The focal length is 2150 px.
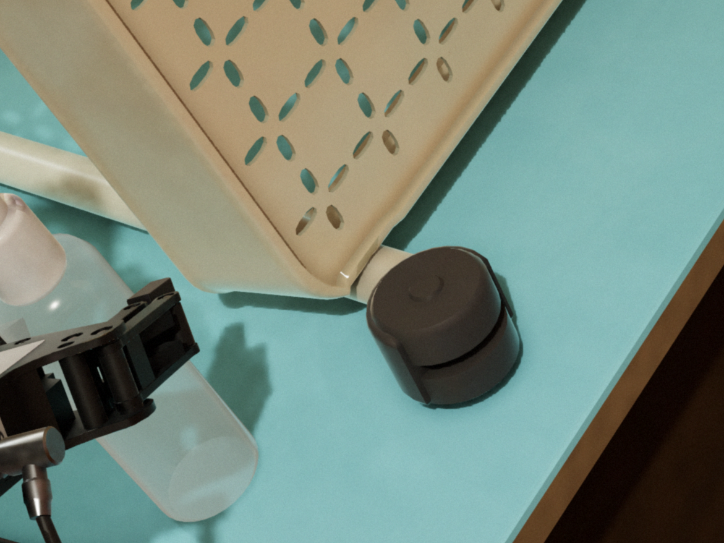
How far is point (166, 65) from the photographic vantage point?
1.975ft

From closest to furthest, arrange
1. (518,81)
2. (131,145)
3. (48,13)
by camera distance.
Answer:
(48,13)
(131,145)
(518,81)

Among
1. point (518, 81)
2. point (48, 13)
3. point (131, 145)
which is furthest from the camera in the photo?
point (518, 81)

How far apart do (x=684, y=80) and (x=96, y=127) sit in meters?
0.196

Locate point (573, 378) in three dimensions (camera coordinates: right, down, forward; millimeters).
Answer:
(63, 32, 639)

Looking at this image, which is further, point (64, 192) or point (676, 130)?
point (64, 192)

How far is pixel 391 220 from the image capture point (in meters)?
0.677

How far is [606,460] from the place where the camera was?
733mm

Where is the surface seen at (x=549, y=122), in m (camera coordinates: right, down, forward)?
(0.062, -0.049, 0.714)

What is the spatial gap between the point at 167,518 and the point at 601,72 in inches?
8.12

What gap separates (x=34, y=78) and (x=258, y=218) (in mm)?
77

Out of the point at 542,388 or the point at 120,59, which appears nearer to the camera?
the point at 120,59

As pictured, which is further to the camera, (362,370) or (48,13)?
(362,370)

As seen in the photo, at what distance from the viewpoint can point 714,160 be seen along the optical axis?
67.0 cm

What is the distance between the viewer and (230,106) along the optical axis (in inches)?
24.53

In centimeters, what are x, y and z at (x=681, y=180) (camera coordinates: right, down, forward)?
(10.0, -2.8, 67.1)

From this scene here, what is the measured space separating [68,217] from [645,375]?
0.825 feet

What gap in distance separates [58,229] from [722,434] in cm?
25.5

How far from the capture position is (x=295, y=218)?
0.653 meters

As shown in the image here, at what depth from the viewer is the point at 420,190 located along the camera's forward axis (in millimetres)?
684

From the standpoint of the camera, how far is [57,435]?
1.655ft

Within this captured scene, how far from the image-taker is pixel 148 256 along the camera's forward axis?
764mm

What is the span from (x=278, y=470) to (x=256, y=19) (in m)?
0.143
